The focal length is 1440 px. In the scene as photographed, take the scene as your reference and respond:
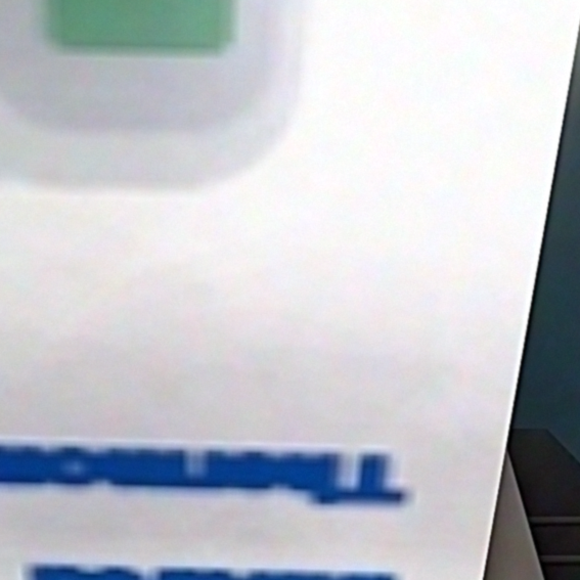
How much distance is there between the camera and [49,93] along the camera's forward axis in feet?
0.227

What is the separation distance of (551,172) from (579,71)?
25.2cm

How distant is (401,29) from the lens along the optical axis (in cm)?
6.8

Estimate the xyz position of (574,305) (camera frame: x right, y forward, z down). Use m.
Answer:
(0.068, 0.350, 0.004)

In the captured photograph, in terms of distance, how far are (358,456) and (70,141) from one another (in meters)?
0.025

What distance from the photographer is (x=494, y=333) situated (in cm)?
7.8

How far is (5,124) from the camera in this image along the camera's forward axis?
0.070 m

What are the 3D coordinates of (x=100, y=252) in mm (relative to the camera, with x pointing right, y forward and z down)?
(-10, 74, -2)

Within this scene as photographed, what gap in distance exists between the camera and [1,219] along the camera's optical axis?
0.073m

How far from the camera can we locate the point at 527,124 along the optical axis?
0.232ft

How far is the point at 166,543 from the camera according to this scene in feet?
0.281

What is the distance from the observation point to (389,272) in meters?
0.075

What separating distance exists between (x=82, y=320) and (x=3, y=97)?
0.013 metres

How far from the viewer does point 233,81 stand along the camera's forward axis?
6.9 cm

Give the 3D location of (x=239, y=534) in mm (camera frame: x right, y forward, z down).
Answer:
(-3, 85, 15)
